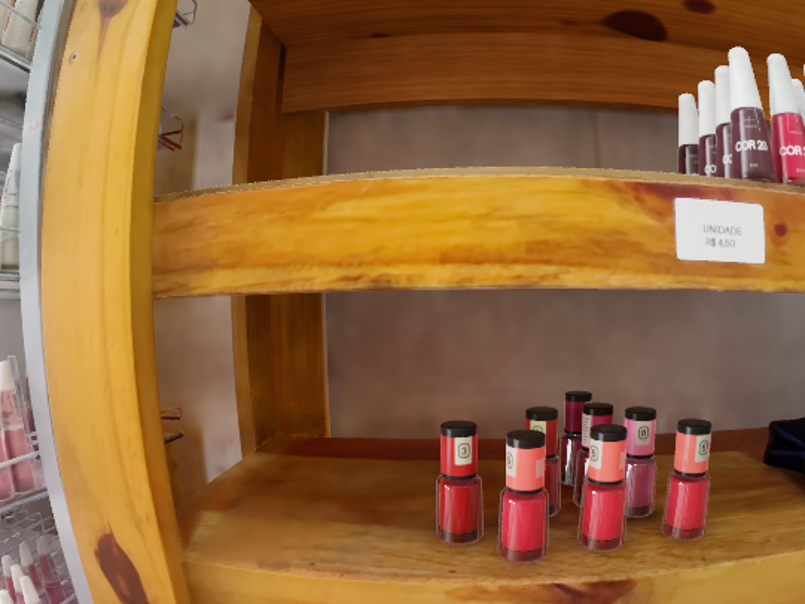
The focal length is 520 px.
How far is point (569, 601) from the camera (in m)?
0.25
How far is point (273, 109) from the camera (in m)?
0.52
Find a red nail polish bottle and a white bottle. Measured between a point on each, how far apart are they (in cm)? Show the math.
Red nail polish bottle: pixel (531, 513), depth ≈ 27.0 cm
White bottle: pixel (12, 204), depth ≈ 24.6 cm
Difference in the image plane ≈ 38.7 cm
Depth difference = 27.0 − 24.6 = 2.4 cm
Total distance = √(difference in the image plane² + depth difference²) = √(38.7² + 2.4²) = 38.8 cm
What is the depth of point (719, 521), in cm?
30.8
